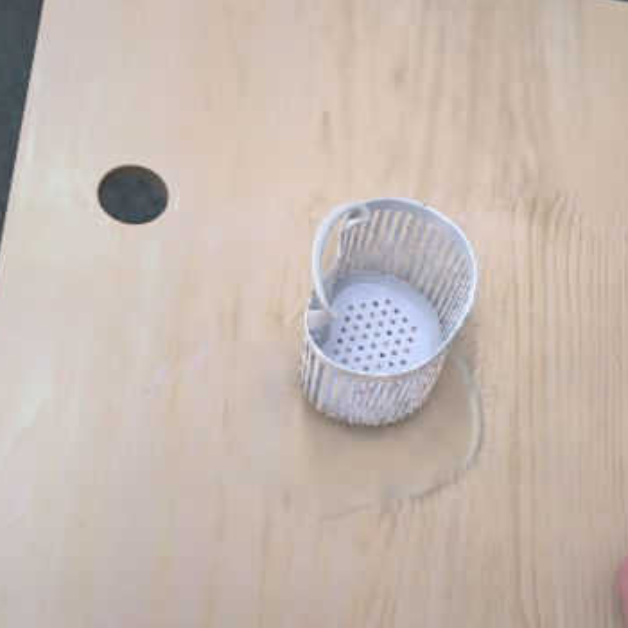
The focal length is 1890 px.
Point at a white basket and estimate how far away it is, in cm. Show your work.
Location: (323, 304)
Opposite edges: (378, 425), (401, 197)
Span in the image = √((401 − 378)² + (425 − 197)²) = 229 px
True span ≈ 15.5 cm
Distance from the camera = focal length × true span ÷ span in the image = 1890 × 15.5 ÷ 229 = 127.9 cm
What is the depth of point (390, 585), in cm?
124.0
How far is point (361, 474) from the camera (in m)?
1.276
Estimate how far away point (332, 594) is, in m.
1.229
